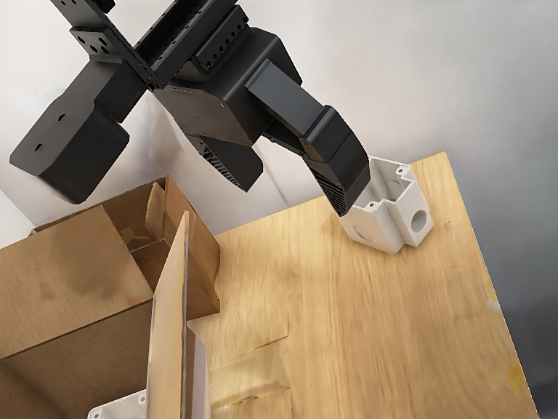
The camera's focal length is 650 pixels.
Operator: Need depth of the point at (136, 74) from the camera.
Options: 340mm | 709mm
Robot: 340mm
Operator: How far back from the lens is the point at (229, 109)?
Options: 182mm | 367mm | 91mm | 737mm
Robot: 367mm
Operator: Compute the depth of the point at (112, 363) in camera coordinates.
Options: 920mm | 480mm
Robot: 480mm
